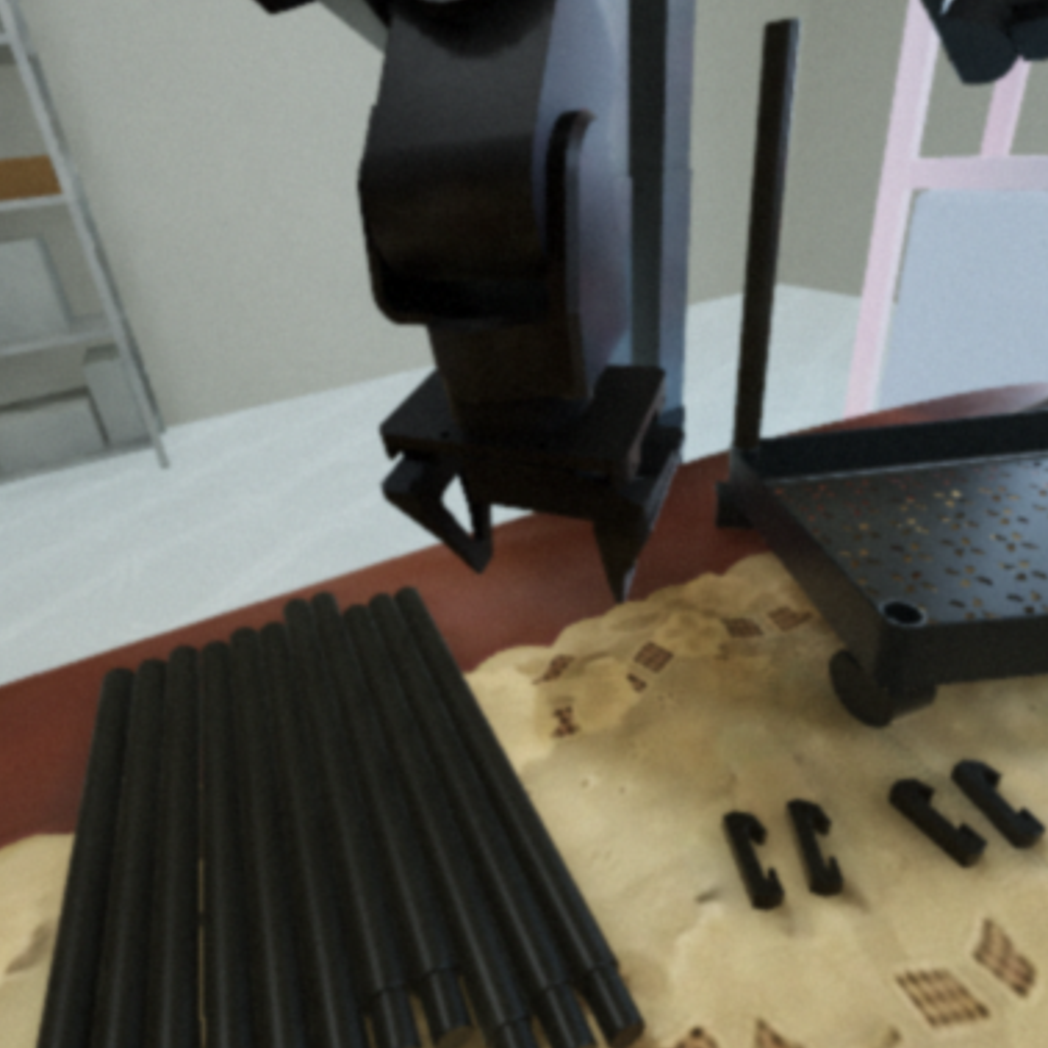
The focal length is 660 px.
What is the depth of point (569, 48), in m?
0.192
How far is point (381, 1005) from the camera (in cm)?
21.0
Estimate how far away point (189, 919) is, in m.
0.241
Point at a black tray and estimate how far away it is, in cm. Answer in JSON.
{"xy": [902, 680], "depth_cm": 28.2}
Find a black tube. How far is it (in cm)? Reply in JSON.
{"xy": [586, 974], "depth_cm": 21.2}
